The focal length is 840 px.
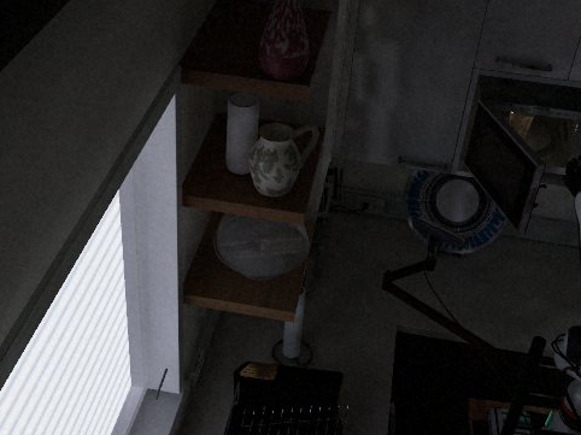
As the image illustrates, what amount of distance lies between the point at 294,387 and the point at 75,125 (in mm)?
1448

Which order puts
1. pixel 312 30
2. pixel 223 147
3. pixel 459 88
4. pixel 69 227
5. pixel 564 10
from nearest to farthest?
pixel 69 227 → pixel 312 30 → pixel 223 147 → pixel 564 10 → pixel 459 88

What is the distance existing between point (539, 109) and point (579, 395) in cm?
93.5

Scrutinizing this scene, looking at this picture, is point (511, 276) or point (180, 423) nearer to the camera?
point (180, 423)

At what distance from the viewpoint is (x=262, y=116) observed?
2.451m

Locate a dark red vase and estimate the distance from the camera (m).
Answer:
(291,50), 1.848 m

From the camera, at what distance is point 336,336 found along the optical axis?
300.0 centimetres

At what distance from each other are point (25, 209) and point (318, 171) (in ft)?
4.635

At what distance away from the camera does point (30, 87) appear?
115.9cm

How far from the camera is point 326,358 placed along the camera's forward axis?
9.564ft

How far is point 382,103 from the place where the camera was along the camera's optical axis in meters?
2.845

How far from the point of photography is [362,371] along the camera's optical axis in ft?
9.448

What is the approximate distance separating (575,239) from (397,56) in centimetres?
127.6

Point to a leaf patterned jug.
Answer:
(281, 165)

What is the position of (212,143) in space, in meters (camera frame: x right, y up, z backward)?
(-0.217, 0.205, -2.335)

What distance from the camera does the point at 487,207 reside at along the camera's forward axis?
11.069 ft

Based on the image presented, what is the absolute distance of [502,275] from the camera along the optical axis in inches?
131.04

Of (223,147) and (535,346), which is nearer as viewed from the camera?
(535,346)

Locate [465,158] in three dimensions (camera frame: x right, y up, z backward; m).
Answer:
(0.614, 0.207, -2.948)
